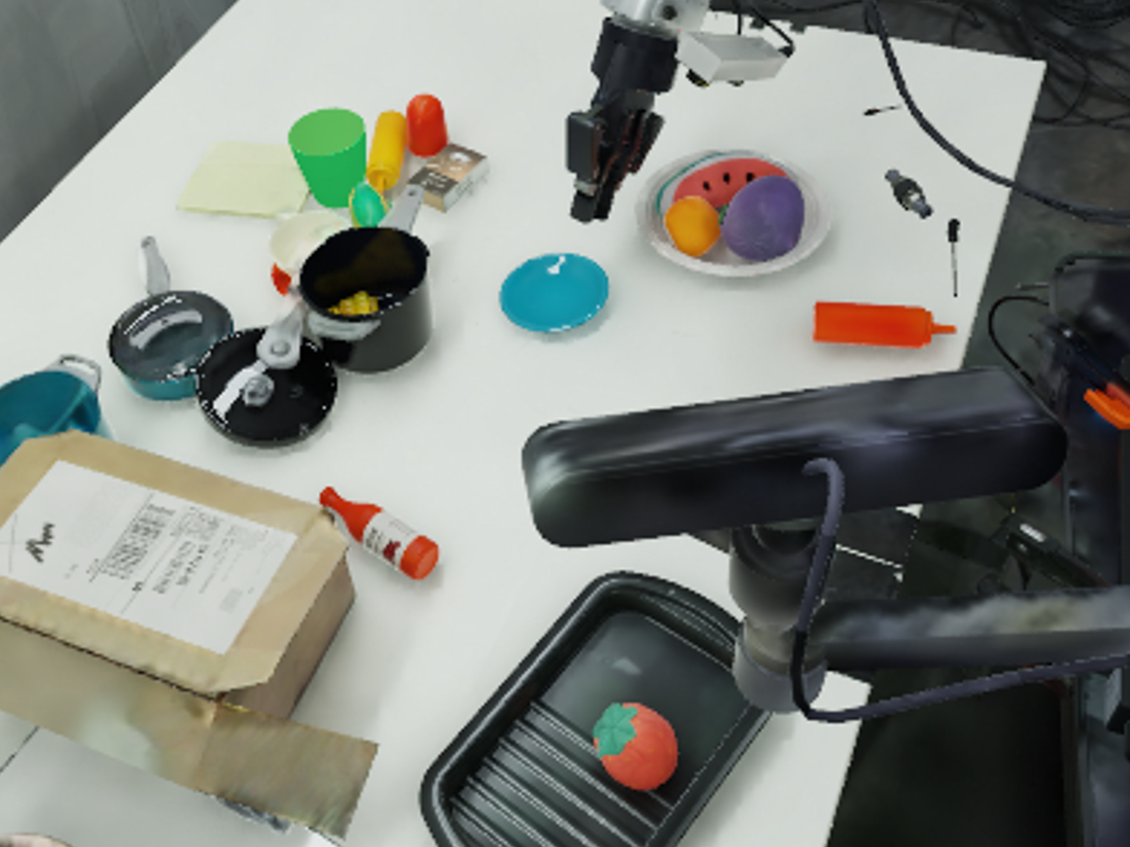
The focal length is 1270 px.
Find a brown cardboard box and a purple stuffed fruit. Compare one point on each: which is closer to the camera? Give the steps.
Brown cardboard box: pixel (70, 534), depth ≈ 89.5 cm
Purple stuffed fruit: pixel (776, 205), depth ≈ 112.0 cm
Depths: 89.5 < 112.0
Answer: brown cardboard box
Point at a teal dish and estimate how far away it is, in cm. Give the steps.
Position in the image: (560, 280)
Opposite edges: (498, 293), (607, 293)
Apparent span = 607 - 498 = 109 px
Actual span ≈ 9.9 cm
Distance from the camera = focal length × actual span / apparent span = 1270 × 9.9 / 109 = 115.3 cm
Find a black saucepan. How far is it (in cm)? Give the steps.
Position in the image: (367, 344)
Opposite edges: (359, 227), (373, 373)
Apparent span = √((373 - 359)² + (373 - 227)²) = 147 px
Actual span ≈ 13.5 cm
Distance from the camera = focal length × actual span / apparent span = 1270 × 13.5 / 147 = 116.6 cm
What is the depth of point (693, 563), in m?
0.955
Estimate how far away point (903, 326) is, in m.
1.049
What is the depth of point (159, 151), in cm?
139.2
